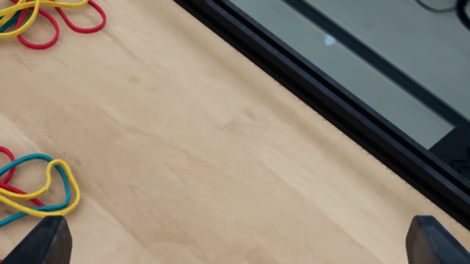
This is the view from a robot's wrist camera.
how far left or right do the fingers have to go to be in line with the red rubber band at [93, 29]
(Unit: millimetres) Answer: Best guess: 102 mm left.
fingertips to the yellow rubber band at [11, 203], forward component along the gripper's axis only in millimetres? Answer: 103 mm from the fingertips.
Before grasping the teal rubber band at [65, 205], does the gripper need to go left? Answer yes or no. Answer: Yes
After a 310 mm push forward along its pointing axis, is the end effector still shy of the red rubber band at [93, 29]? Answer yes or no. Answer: No
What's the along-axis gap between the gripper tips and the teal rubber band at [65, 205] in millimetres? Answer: 111 mm.
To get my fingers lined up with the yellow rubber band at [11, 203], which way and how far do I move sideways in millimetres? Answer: About 119 mm left, I think.
